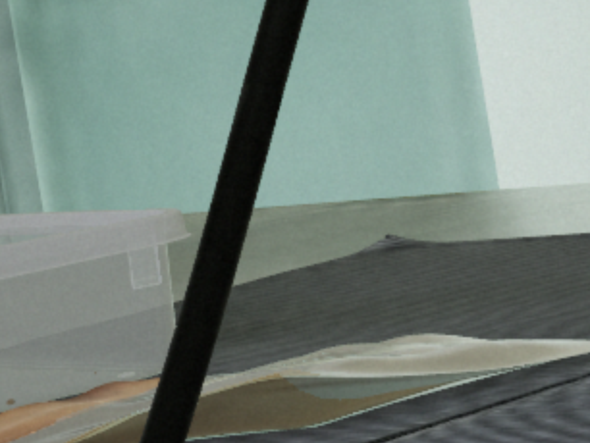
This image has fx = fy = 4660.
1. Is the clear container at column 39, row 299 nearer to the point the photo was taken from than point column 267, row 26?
no
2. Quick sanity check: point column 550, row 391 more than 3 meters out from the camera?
no
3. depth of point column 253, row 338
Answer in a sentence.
In this image, the depth of point column 253, row 338 is roughly 1.47 meters.
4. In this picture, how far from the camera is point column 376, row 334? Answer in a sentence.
From where the picture was taken, point column 376, row 334 is about 1.43 meters away.
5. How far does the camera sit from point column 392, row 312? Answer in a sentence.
The estimated depth of point column 392, row 312 from the camera is 1.48 meters.
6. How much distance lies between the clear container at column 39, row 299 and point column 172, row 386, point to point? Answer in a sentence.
A string stretched from the clear container at column 39, row 299 to point column 172, row 386 would measure 0.85 meters.
